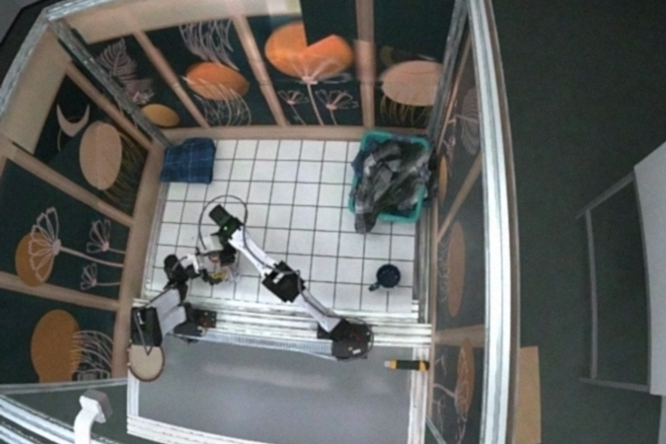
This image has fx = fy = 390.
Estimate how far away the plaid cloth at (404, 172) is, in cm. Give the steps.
Physical span ≈ 35.0 cm
Opposite edges: (356, 197), (436, 156)
Span in the image = √((436 − 356)² + (197 − 156)²) = 90 px
Depth = focal length × physical span / span in the image = 390 × 35.0 / 90 = 151.7 cm
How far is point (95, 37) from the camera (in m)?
0.910
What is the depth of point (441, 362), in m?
1.132
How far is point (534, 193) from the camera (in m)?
2.387
